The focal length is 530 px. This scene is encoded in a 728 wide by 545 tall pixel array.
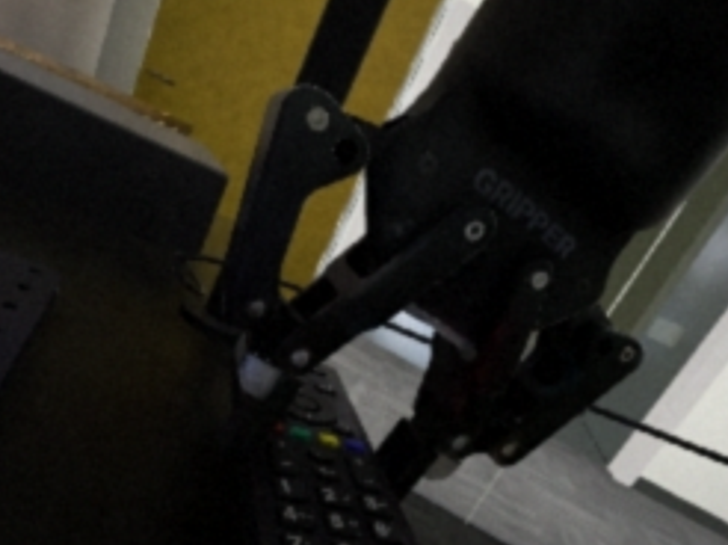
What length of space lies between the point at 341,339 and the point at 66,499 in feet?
0.315

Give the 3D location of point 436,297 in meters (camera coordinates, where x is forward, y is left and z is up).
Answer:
(0.154, -0.020, -0.009)

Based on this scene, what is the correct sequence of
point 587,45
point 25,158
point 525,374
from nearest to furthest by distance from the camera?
point 587,45 → point 525,374 → point 25,158

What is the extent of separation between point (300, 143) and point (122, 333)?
0.186m

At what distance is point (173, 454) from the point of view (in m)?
0.186

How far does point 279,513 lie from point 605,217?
0.121m

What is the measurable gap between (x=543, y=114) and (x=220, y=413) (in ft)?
0.589

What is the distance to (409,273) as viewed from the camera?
141mm

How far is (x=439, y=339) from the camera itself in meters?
0.183

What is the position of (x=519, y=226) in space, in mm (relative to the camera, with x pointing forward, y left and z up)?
(155, -42, 10)

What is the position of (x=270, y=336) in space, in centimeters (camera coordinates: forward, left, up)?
(14.5, 2.7, -1.9)

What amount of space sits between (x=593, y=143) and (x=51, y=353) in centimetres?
21.2

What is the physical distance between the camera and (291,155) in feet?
0.423

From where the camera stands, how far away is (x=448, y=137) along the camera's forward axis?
0.142 meters

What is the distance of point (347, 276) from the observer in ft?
0.500

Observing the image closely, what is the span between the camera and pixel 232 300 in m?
0.133

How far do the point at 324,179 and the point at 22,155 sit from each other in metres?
0.386

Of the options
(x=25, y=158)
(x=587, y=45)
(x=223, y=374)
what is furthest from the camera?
(x=25, y=158)

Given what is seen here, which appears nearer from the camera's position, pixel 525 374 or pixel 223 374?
pixel 525 374

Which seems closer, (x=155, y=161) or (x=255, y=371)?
(x=255, y=371)

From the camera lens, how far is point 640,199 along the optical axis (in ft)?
0.450

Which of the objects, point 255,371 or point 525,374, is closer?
point 255,371

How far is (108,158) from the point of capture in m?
0.433
